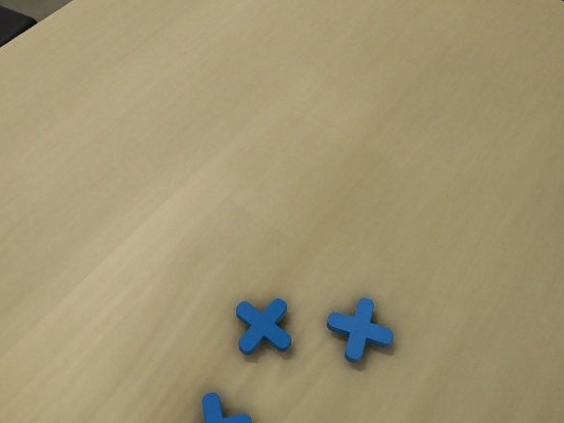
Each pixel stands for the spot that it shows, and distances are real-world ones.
| point-to-point distance point <226, 226>–point <397, 94> | 219 millimeters |
| the blue cross near <267, 319> observed depth | 364 millimeters |
| point <226, 226> depth | 415 millimeters |
| point <263, 196> distance from viewpoint | 432 millimeters |
| point <522, 28>-point <532, 302> closer to camera | point <532, 302> |
| depth reading for point <374, 39> | 544 millimeters |
| point <64, 264> distance from viewpoint | 391 millimeters |
